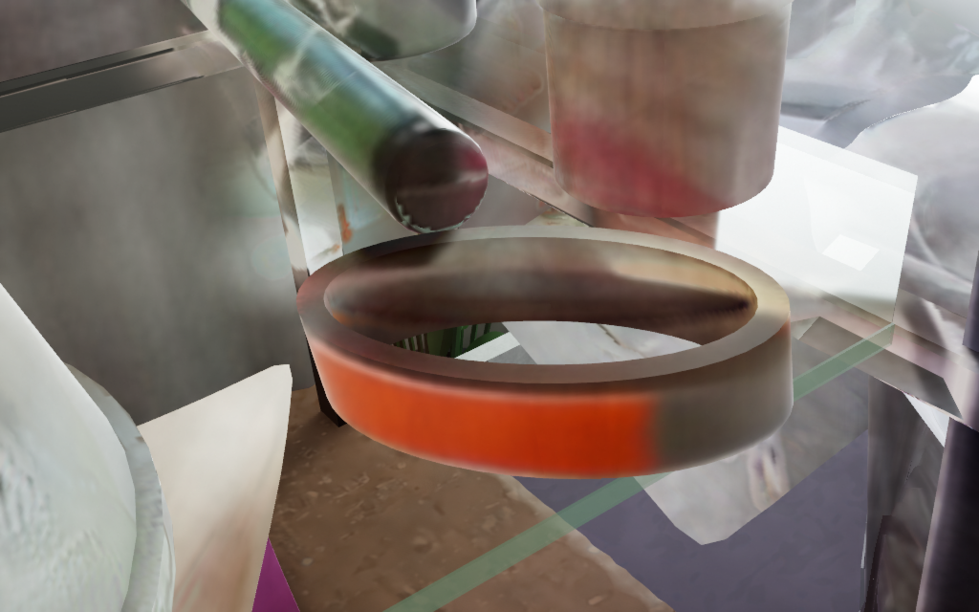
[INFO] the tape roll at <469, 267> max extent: 6.4cm
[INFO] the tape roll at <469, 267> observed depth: 16.3cm
